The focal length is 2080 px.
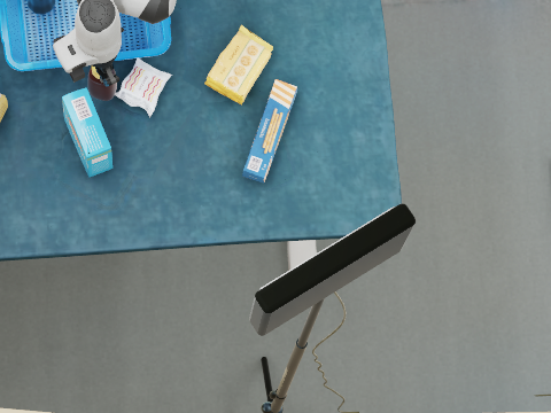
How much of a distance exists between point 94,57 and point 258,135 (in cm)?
49.5

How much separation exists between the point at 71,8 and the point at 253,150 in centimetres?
50.8

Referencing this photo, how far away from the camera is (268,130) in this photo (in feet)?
14.441

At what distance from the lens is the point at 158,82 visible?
14.534 ft

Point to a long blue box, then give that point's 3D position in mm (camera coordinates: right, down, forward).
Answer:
[276,113], at (1, -198, 4412)

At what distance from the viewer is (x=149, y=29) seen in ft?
14.673

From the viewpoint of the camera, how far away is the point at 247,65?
4.428 metres

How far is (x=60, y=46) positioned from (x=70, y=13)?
1.429ft

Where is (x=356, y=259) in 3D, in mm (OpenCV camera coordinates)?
(125, 82, 3213)

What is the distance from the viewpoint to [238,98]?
442.0 cm

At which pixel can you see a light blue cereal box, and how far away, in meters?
(87,142), 4.249 meters

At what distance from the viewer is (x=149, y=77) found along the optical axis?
4429mm

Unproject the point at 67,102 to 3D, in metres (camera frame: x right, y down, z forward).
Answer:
(-0.427, -0.213, 4.267)

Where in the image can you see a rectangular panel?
(335, 259)

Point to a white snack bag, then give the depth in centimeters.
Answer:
(144, 78), 442.3 centimeters

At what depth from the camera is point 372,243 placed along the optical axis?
10.549 ft

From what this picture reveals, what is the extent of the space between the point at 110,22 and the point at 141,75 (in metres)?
0.506

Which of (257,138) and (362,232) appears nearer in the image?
(362,232)

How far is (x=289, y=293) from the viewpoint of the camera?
3188 millimetres

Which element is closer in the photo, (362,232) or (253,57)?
(362,232)

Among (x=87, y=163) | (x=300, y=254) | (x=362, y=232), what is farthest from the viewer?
(x=300, y=254)
